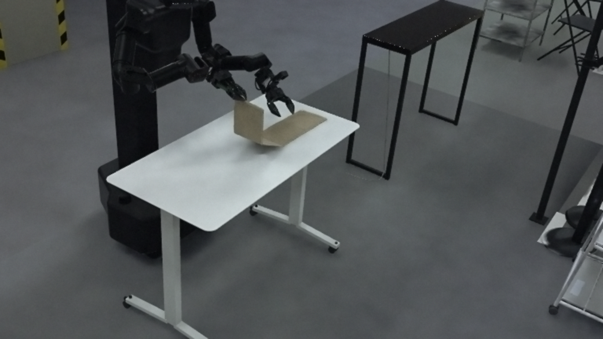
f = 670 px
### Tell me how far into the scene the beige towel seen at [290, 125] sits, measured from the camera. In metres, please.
3.33 meters.

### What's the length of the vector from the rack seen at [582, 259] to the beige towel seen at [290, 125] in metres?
1.58 meters.

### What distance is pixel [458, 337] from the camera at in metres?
3.27 meters.

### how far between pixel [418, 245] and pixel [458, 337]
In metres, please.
0.73 meters.

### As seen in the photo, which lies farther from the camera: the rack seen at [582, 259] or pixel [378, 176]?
Pixel [378, 176].

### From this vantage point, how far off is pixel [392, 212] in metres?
4.15 meters.

